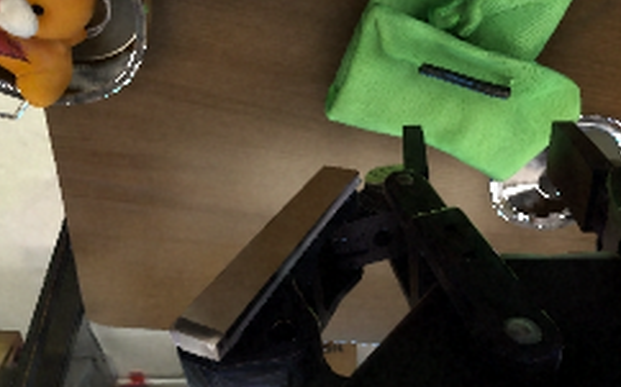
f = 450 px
From the orange plush toy at (29, 37) to the point at (560, 11) it is 24.1 cm.
From the point at (483, 111) to the point at (509, 280) it is 17.4 cm.
From the point at (298, 152) to the point at (450, 285) it is 20.8 cm.
From the point at (578, 57) to the point at (11, 34) it is 27.5 cm.
Of the point at (509, 280) and the point at (483, 111), the shallower in depth is the point at (509, 280).
The orange plush toy at (29, 37) has a depth from the camera of 21.1 cm.
